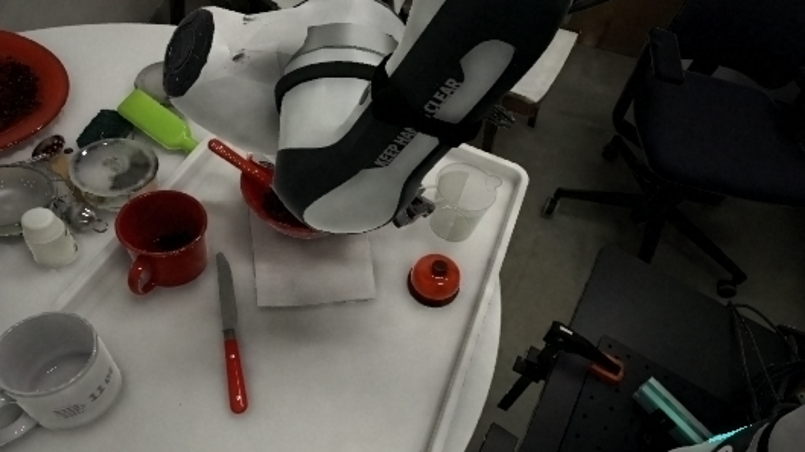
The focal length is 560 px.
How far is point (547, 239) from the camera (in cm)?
184.2
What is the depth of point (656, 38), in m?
1.505
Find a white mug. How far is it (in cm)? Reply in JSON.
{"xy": [49, 358], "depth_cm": 57.2}
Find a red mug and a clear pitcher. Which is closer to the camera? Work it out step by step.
Red mug: at (133, 229), depth ~ 65.0 cm
Clear pitcher: at (452, 213), depth ~ 71.6 cm
Comparison: 65.0 < 71.6
Closer to the camera: red mug
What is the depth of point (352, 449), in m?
0.613
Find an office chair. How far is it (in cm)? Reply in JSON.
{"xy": [775, 6], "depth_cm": 158.0}
